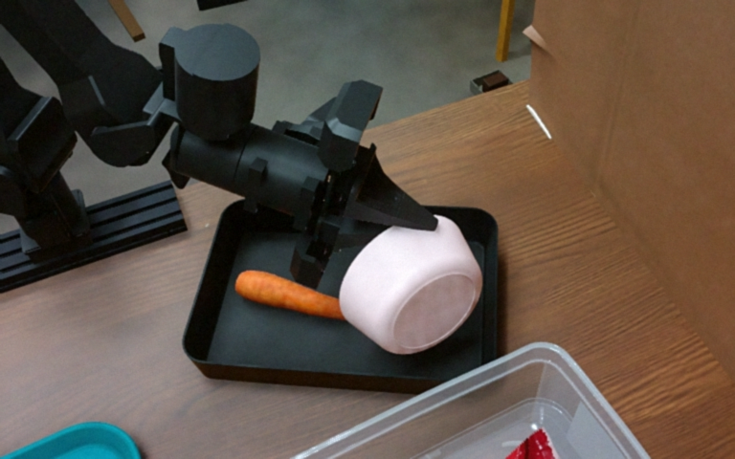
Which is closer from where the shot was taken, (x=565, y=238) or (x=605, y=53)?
(x=605, y=53)

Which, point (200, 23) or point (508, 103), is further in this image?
point (200, 23)

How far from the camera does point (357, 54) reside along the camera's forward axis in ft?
7.075

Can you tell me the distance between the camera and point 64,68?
545mm

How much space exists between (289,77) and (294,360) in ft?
5.031

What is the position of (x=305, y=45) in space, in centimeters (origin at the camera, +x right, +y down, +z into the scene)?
(-17.8, -53.1, 220.0)

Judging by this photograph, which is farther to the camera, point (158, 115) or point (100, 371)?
point (100, 371)

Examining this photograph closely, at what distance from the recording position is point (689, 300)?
67.1 centimetres

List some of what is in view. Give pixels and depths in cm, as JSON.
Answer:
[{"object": "orange carrot", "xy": [262, 290], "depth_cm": 70.4}, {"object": "pink bowl", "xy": [423, 272], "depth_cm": 56.5}]

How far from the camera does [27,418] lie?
2.195 ft

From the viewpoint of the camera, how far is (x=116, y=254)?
78.0 centimetres

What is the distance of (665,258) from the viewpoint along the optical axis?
687 mm

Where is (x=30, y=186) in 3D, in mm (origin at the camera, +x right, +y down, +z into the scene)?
(-290, -37, 656)

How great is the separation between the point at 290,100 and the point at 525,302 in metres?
1.448

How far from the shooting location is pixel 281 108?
6.673 ft

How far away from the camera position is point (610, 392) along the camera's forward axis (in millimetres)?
648

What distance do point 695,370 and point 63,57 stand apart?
564mm

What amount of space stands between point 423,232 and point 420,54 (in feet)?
5.360
